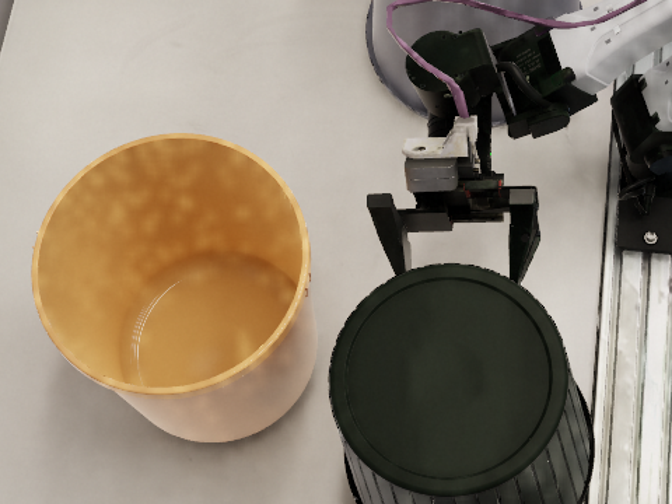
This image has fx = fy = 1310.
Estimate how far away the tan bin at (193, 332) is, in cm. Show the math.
True size ≈ 29.8 cm
Opposite edges: (62, 189), (313, 365)
Apparent size = √((313 - 62)² + (365 - 189)²) = 307 px
Distance from the camera = focal length · true size / apparent size = 1310 · 29.8 / 307 = 127.2 cm
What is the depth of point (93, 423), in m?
1.361
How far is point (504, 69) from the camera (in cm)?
112.7
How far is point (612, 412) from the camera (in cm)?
133.9
